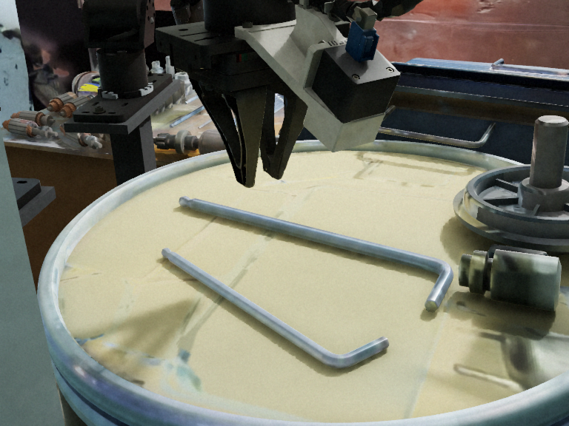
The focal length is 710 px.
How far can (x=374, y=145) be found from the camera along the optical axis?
67.1 cm

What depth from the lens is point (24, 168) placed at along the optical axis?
4.319ft

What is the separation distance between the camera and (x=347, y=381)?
372 mm

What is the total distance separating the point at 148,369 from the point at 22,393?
315 millimetres

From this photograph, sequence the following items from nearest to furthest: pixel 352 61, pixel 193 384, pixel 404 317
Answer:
1. pixel 352 61
2. pixel 193 384
3. pixel 404 317

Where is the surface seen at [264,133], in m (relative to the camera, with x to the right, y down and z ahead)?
(-0.013, -0.052, 0.463)

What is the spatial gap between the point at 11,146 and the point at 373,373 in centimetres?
110.0

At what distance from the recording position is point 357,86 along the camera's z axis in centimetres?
33.2

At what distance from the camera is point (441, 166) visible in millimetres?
635

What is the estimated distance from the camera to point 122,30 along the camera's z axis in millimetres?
925

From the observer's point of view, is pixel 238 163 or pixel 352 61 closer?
pixel 352 61

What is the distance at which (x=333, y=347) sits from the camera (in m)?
0.398

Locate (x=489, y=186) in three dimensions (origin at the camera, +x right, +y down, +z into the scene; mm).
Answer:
(156, -21, 540)

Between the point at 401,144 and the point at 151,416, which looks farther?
the point at 401,144

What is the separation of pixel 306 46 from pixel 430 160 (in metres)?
0.301

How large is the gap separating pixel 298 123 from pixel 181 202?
0.168m

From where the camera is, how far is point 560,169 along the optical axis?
489mm
